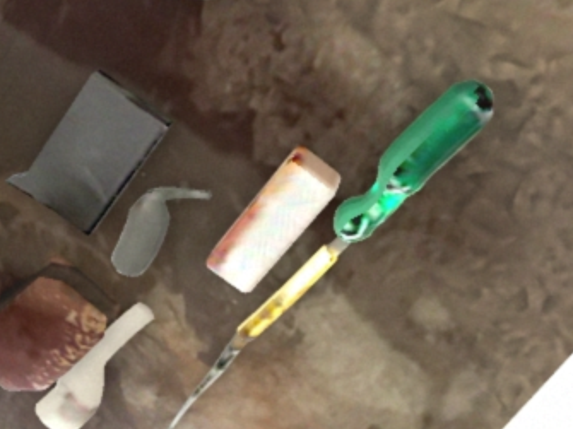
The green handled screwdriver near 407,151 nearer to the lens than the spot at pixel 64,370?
yes
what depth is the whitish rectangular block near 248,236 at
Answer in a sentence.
The z-distance from the camera to the whitish rectangular block near 248,236 is 42 centimetres.
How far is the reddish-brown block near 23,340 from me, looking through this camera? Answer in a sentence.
Along the camera's viewing axis, the reddish-brown block near 23,340 is 50 centimetres out.
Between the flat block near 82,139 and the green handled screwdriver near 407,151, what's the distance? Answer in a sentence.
The Euclidean distance from the flat block near 82,139 to the green handled screwdriver near 407,151 measures 20 centimetres.
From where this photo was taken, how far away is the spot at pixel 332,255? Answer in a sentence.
The scene depth at the spot at pixel 332,255 is 42 centimetres.
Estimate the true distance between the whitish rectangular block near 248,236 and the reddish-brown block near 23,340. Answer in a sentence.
A string stretched from the whitish rectangular block near 248,236 to the reddish-brown block near 23,340 would measure 19 centimetres.
